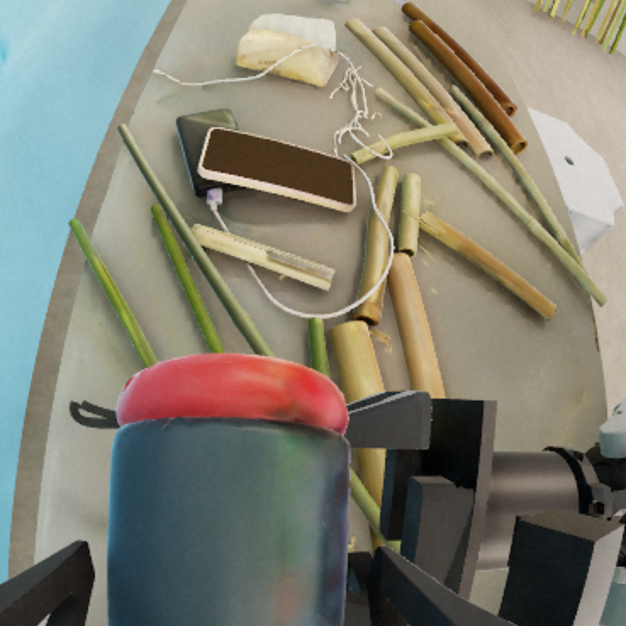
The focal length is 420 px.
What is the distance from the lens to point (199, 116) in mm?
472

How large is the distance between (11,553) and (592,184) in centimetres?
195.8

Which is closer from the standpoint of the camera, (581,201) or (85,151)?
(581,201)

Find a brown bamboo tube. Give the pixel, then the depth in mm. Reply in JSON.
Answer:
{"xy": [452, 60], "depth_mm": 622}

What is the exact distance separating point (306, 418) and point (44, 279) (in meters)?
1.36

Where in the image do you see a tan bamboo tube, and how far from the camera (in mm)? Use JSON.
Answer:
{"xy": [413, 343], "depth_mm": 406}

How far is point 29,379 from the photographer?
1.06 meters

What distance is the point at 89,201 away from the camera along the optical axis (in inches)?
53.66

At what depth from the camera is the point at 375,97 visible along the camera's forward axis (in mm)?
575

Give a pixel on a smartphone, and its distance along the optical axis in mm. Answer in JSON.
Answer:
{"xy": [301, 178], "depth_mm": 447}

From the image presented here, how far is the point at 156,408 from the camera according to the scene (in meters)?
0.07

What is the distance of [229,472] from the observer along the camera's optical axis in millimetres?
65

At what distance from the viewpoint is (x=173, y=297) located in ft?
1.30

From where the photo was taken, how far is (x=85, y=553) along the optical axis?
8.3cm

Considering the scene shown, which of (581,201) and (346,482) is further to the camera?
(581,201)

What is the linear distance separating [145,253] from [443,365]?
1.066 ft

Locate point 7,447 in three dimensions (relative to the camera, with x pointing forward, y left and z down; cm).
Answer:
(91.7, 85.4, 34.7)

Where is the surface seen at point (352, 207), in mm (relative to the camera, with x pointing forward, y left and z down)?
(455, -44, -116)

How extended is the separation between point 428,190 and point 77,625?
1.762 ft

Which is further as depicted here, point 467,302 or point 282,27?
point 282,27

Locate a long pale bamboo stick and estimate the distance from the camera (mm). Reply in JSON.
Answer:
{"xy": [482, 177], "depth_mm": 530}
